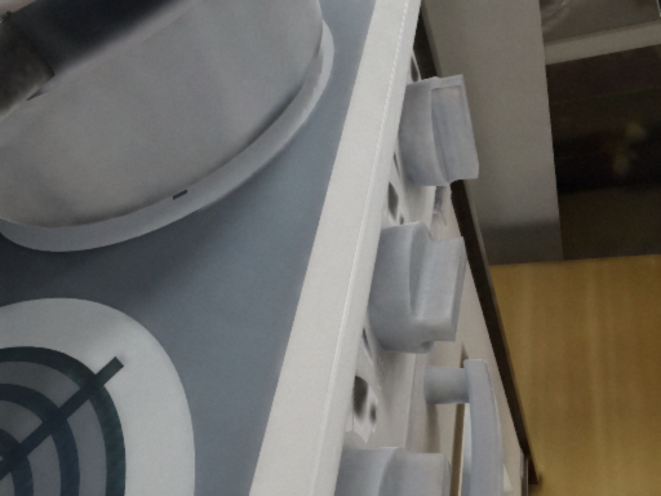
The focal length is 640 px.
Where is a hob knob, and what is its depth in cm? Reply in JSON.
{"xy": [433, 149], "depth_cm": 22.1}
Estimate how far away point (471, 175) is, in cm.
24.1
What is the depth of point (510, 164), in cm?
77.3
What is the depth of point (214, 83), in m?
0.146
